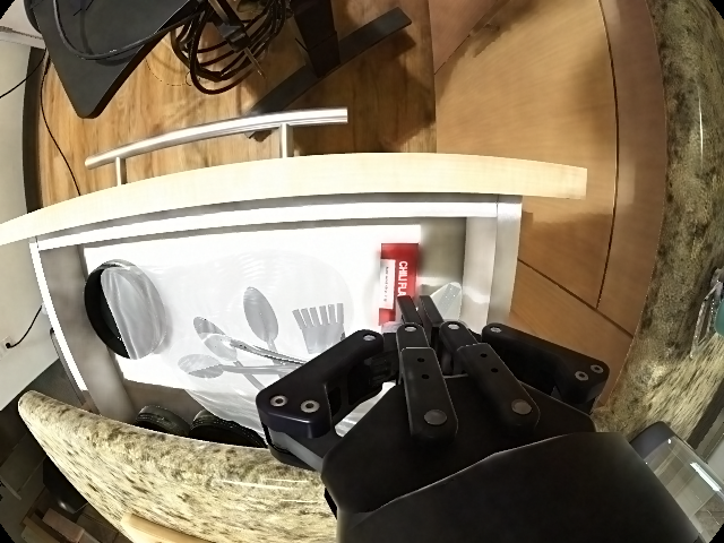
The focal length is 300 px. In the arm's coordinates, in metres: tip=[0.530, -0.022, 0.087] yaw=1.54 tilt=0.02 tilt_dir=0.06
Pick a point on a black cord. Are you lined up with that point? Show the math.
Black cord: at (147, 40)
Where the gripper would land: (398, 276)
Gap right in the image: about -0.197 m
Gap up in the image: about 0.207 m
Image right, in the arm's axes = (cos(yaw), sin(yaw)) = (cos(1.54), sin(1.54)) = (0.031, 1.000)
Image up, in the arm's axes = (-sin(yaw), cos(yaw)) = (-1.000, 0.031)
Move = gap right * image right + gap up * image up = -0.197 * (0.031, 1.000) + 0.207 * (-1.000, 0.031) = (-0.213, -0.191) m
Goal = tip + move = (0.530, -0.022) + (-0.213, -0.191) = (0.317, -0.213) m
Distance to move = sqrt((-0.213)^2 + (-0.191)^2) = 0.286 m
Lined up (within 0.02 m)? 0.286 >= 0.02, so no
